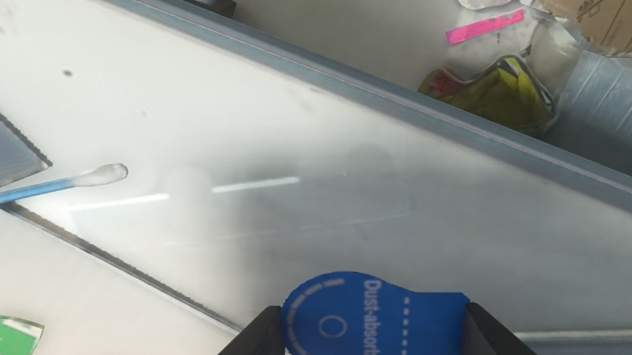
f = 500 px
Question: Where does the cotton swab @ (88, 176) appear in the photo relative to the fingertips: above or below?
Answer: The cotton swab @ (88, 176) appears above the fingertips in the photo.

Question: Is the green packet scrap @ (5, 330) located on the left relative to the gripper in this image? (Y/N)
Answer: Y

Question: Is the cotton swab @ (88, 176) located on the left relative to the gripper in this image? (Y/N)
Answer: Y

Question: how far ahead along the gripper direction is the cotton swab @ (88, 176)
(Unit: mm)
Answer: Approx. 34 mm.

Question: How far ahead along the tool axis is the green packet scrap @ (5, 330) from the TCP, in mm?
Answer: Still 31 mm.

